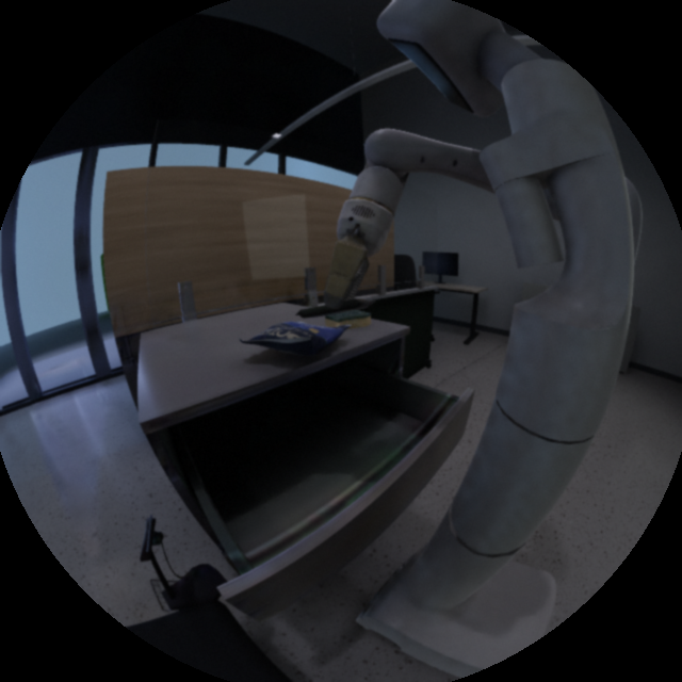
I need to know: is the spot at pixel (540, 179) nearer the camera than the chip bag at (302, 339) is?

yes

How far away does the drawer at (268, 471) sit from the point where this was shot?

45.5 cm

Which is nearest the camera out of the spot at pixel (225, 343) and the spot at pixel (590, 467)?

the spot at pixel (225, 343)

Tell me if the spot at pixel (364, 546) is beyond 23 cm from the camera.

yes

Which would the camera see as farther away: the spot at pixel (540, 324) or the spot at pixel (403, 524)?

the spot at pixel (403, 524)

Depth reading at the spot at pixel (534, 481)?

16.6 cm

